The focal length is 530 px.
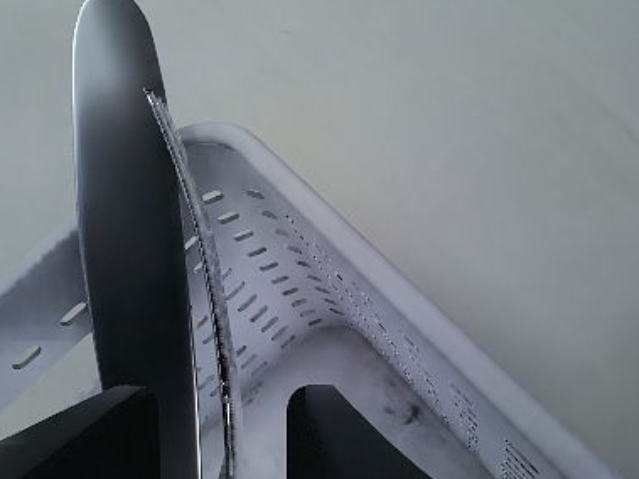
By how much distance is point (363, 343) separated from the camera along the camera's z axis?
0.16 metres

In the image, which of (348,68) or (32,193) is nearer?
(348,68)

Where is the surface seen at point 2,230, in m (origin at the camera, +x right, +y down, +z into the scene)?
(-0.140, -0.004, 0.228)

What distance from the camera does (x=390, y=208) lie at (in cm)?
17.8

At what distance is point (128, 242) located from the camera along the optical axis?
0.09 meters

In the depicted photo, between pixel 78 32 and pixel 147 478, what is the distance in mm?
72

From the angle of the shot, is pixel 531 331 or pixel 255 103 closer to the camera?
pixel 531 331

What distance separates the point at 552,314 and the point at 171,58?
0.19 m

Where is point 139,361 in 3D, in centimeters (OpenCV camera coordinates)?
(-3.2, 2.1, 9.1)

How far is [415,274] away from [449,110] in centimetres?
6.1

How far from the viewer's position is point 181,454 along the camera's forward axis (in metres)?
0.09

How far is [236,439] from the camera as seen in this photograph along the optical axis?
0.251 feet

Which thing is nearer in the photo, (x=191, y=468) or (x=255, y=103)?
(x=191, y=468)

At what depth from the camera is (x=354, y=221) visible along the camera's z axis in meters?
0.18

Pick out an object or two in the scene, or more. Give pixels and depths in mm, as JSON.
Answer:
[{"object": "silver fork", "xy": [235, 424], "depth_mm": 76}]

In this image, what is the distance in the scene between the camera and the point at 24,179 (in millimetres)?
237

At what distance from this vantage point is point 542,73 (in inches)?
7.17
